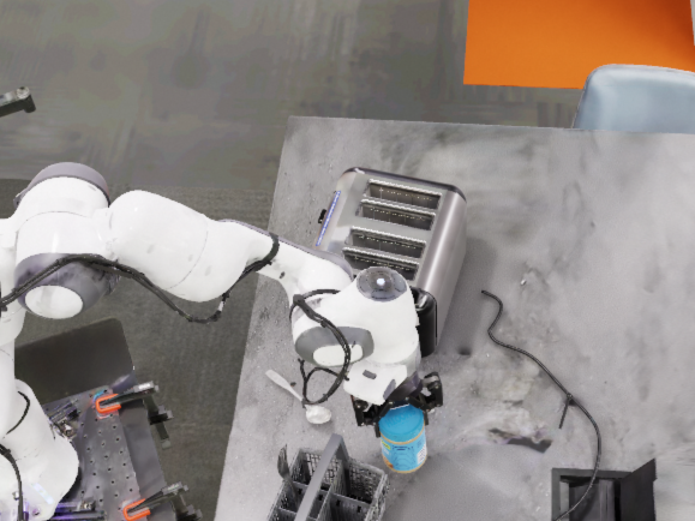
Depth of the blue jar seen at (395,454) from the viewer? Report lengths in feet.
Answer: around 6.5 ft
I need to know: is the spot at (454,317) over 10 ft from the camera? Yes or no?
Answer: no
Distance of the spot at (215,366) from the lens? Report lengths in feet.
Answer: around 11.1 ft
Please report the distance between the lens and the spot at (103,211). Report lengths in feet.
Answer: around 5.2 ft
Is it more than 6 ft from the camera to the spot at (559,231)? Yes or no?
Answer: yes
how far away is the spot at (456,293) from the camera in this shot
Report lengths in feet.
Answer: around 7.6 ft
Could you estimate how far the spot at (171,205) is from the camera? Report lengths in feet.
Answer: around 5.2 ft
